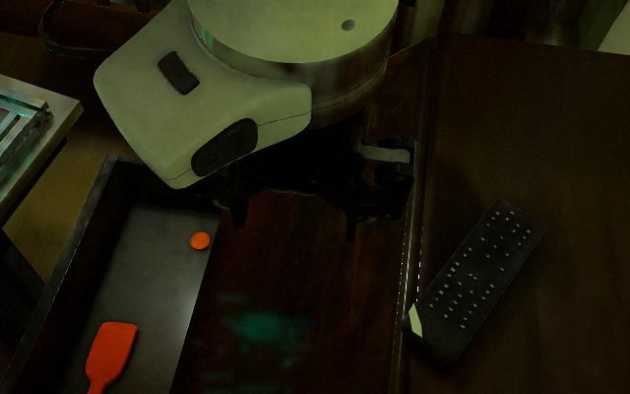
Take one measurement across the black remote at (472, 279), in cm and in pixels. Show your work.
Real span ≈ 5.1 cm
Endpoints: (447, 262), (498, 298)
Apparent span = √((498 - 447)² + (298 - 262)²) = 62 px
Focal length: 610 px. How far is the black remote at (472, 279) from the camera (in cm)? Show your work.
Distance from the camera = focal length · real span / apparent span = 610 · 5.1 / 62 = 50.2 cm
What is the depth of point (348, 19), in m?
0.224
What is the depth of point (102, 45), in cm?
155.8
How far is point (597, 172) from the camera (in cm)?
61.5
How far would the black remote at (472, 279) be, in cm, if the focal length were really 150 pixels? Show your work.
Distance from the camera = focal length · real span / apparent span = 150 · 5.1 / 62 = 12.3 cm
